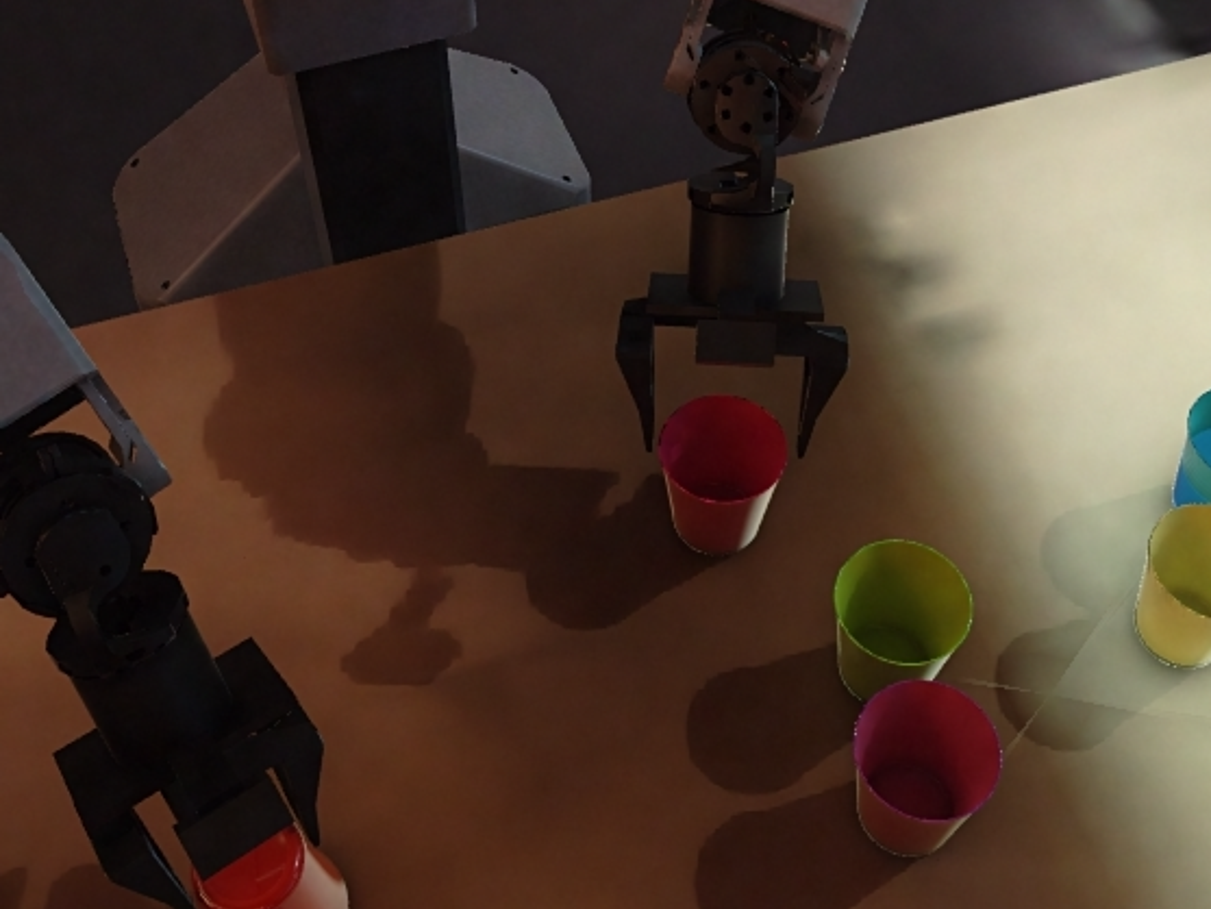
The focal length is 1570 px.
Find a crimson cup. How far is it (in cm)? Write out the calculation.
Location: (722, 516)
Edges: (722, 395), (722, 554)
Apparent size = 554 - 395 = 159 px
Physical size ≈ 9.8 cm
Distance = focal length * physical size / apparent size = 1570 * 9.8 / 159 = 96.8 cm
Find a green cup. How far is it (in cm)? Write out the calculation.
Location: (896, 592)
Edges: (837, 624), (971, 613)
Apparent size = sqrt((971 - 837)^2 + (624 - 613)^2) = 134 px
Physical size ≈ 7.7 cm
Distance = focal length * physical size / apparent size = 1570 * 7.7 / 134 = 90.2 cm
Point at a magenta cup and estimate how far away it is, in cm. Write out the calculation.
Location: (918, 773)
Edges: (860, 819), (975, 703)
Apparent size = sqrt((975 - 860)^2 + (819 - 703)^2) = 163 px
Physical size ≈ 9.1 cm
Distance = focal length * physical size / apparent size = 1570 * 9.1 / 163 = 87.7 cm
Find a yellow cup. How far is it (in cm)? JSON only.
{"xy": [1188, 596], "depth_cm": 96.6}
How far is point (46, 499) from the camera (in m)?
0.648
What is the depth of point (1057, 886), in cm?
85.1
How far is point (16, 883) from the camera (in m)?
0.830
